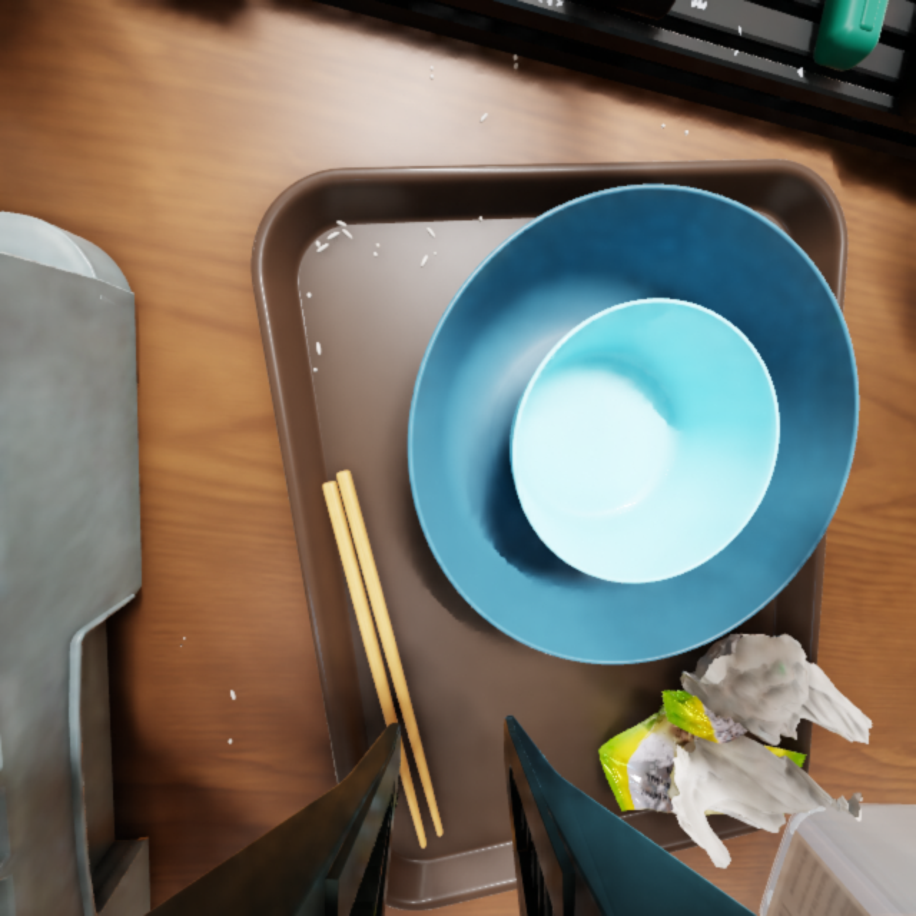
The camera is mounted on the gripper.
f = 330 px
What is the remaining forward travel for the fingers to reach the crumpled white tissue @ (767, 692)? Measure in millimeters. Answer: 100mm.
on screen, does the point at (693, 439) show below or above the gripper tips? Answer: In the 2D image, the point at (693, 439) is above the gripper tips.
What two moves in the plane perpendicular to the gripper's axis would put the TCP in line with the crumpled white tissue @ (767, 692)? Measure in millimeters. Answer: Move the gripper 189mm right and 55mm down.
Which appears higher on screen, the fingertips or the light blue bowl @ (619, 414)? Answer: The light blue bowl @ (619, 414) is higher in the photo.
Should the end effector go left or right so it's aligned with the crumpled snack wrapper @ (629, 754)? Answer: Hmm, right.
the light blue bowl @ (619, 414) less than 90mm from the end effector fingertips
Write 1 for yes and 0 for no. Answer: 0
